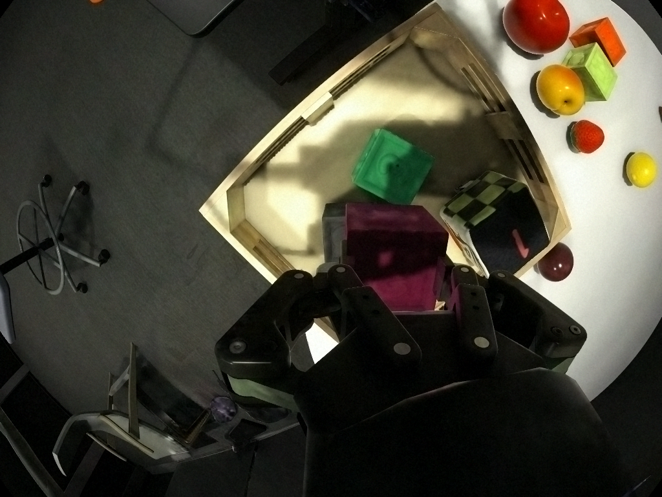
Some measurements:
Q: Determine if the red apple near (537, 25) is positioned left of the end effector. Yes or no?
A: No.
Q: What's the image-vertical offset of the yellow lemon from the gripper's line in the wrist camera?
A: 8.6cm up.
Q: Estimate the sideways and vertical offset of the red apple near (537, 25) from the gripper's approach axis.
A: 16.5cm to the right, 21.0cm up.
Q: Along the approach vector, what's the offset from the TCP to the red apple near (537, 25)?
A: 8.1cm.
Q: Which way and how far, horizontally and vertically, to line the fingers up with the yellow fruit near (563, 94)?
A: 20.3cm to the right, 14.4cm up.
